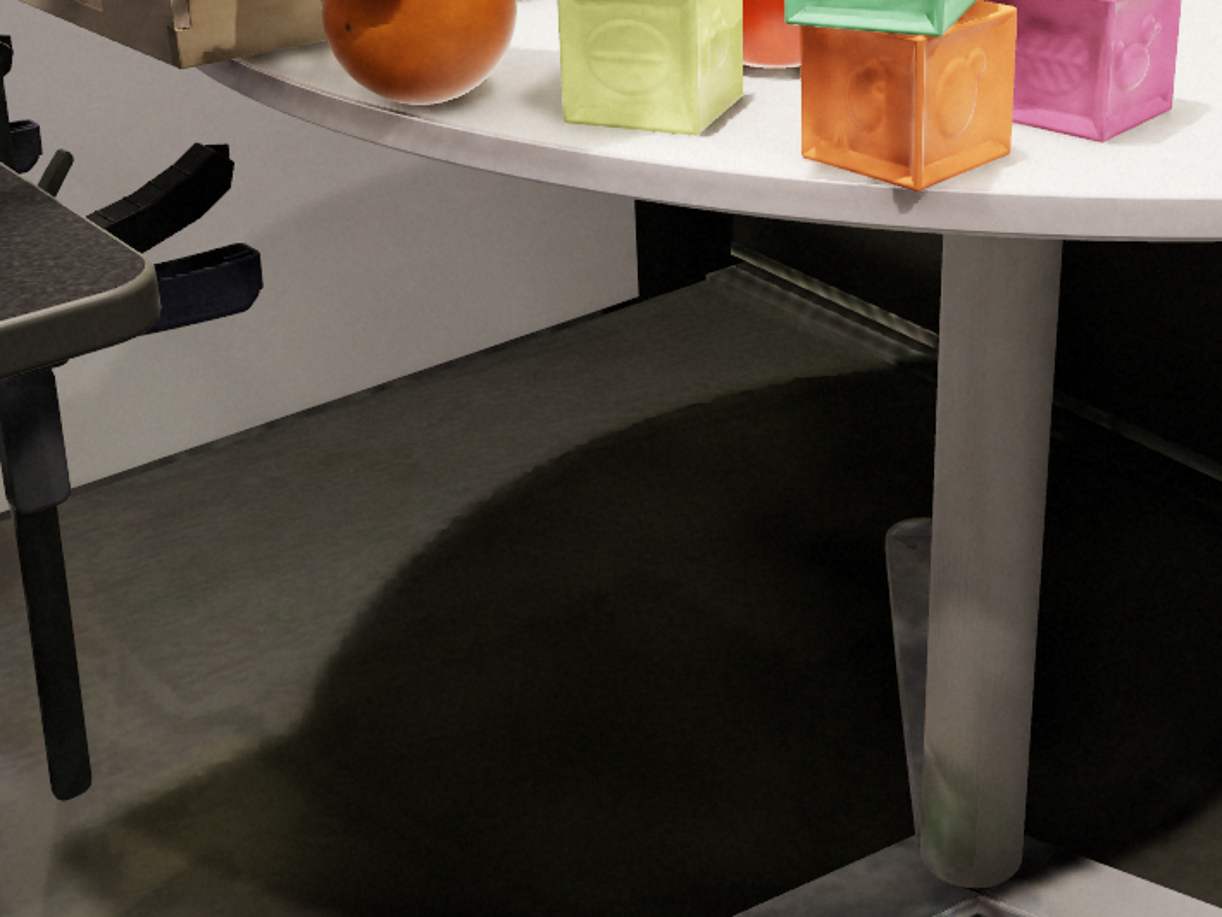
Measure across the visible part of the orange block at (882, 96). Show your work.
Real size ≈ 7.4 cm
Edge pixels: (801, 98), (1013, 94)
Size in pixels = √((1013 - 801)² + (98 - 94)²) = 212 px
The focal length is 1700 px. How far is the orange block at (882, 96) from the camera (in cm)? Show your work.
Depth = focal length · real size / size in pixels = 1700 · 7.4 / 212 = 59.3 cm
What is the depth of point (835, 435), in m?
1.981
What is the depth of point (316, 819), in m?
1.360
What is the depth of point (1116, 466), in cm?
192.1
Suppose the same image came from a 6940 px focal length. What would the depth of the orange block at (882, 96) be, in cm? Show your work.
Depth = focal length · real size / size in pixels = 6940 · 7.4 / 212 = 242.2 cm
